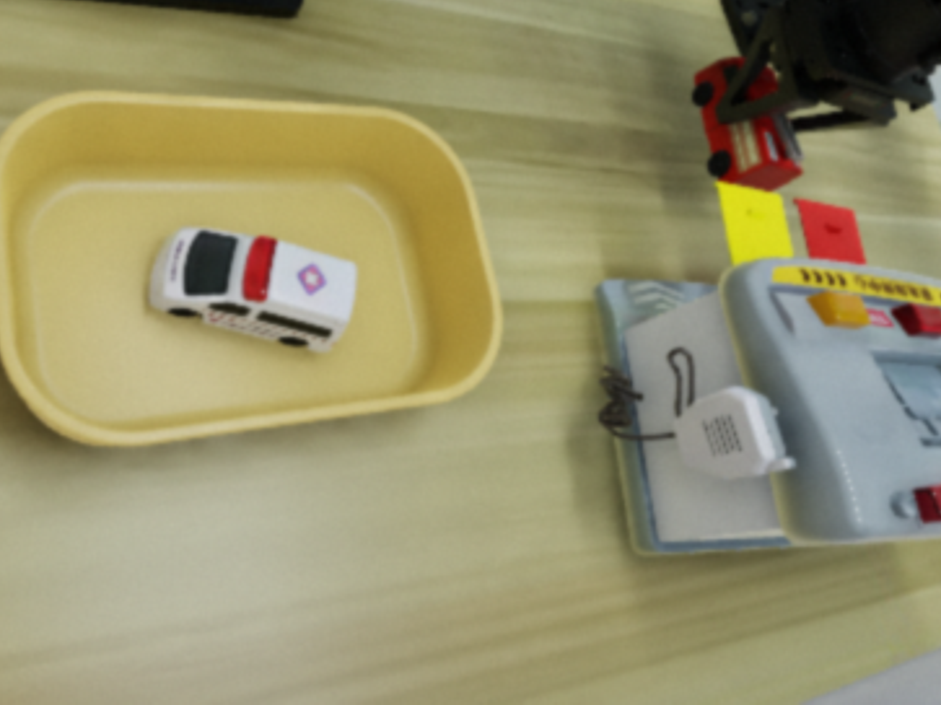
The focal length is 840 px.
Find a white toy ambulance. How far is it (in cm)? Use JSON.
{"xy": [247, 278], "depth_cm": 40.3}
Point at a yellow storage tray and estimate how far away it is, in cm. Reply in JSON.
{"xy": [84, 154], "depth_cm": 41.7}
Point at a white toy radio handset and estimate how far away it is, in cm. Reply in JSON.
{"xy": [716, 431], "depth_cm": 42.0}
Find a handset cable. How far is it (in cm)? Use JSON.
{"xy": [618, 400], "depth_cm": 49.2}
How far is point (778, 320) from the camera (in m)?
0.438
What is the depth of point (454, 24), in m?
0.593
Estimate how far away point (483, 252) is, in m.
0.454
